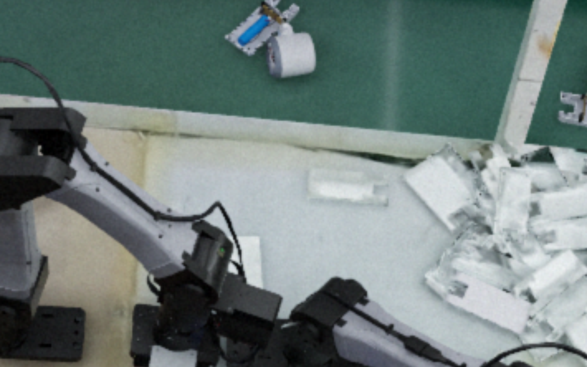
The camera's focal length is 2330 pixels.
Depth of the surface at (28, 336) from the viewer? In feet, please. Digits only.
9.1
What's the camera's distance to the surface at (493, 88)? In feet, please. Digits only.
10.1
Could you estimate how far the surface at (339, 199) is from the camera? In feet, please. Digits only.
9.6
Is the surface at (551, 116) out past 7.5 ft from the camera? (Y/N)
Y
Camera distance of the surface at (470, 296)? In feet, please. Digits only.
9.4
